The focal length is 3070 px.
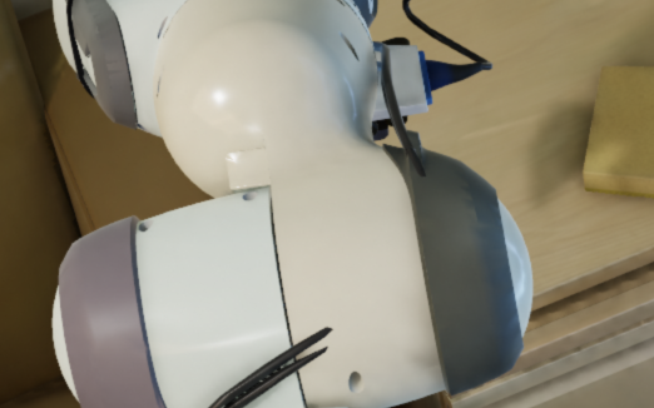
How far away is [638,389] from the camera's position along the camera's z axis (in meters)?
2.431

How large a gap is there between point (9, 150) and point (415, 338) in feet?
4.071

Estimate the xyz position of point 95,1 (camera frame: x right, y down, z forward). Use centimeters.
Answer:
(-12.3, -10.7, 163.5)

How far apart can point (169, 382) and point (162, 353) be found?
14mm

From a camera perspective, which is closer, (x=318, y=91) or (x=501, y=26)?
(x=318, y=91)

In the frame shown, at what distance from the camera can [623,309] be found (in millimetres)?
2357

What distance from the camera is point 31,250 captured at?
2623mm

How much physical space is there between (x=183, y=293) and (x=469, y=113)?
111.0 centimetres

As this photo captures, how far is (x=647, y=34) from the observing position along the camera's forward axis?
248.6cm

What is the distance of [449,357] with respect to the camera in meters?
1.371

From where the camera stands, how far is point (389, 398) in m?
1.390

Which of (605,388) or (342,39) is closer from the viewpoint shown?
(342,39)

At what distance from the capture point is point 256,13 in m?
1.431

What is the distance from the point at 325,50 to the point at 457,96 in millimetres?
1053

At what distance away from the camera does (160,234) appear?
1387 mm

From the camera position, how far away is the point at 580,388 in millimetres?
2400

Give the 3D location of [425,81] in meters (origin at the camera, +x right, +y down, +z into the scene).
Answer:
(0.059, -0.073, 1.848)

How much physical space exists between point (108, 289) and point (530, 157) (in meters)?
1.080

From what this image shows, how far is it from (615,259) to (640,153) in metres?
0.091

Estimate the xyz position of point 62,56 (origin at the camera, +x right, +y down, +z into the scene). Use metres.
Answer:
(-0.224, -0.125, 2.609)
